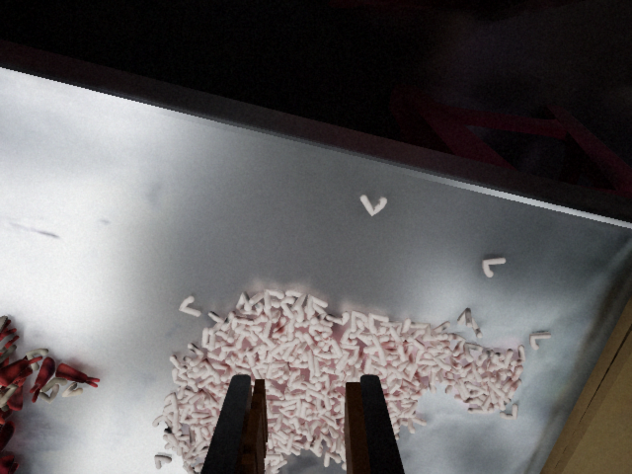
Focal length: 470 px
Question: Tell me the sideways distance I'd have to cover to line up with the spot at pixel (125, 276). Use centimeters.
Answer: The lateral offset of the spot at pixel (125, 276) from the gripper fingertips is 6.2cm to the left.

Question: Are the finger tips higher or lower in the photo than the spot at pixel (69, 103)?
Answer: The finger tips are lower in the photo.

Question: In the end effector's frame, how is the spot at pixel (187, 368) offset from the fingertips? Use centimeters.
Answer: The TCP reaches the spot at pixel (187, 368) after a tool-frame translation of 4.4cm to the left, 4.0cm down and 5.6cm forward.

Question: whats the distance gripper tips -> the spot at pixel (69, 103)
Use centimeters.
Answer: The distance separating the spot at pixel (69, 103) from the fingertips is 10.5cm.

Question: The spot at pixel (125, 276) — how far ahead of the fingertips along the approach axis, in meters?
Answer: Along the gripper's pointing direction, the spot at pixel (125, 276) lies ahead of the fingertips by 0.062m.

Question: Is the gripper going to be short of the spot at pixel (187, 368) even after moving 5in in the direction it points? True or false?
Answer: false

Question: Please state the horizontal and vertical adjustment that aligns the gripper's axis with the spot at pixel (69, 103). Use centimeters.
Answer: Aligning the claw with the spot at pixel (69, 103) in the gripper's own frame takes 6.8cm to the left and 5.2cm up.

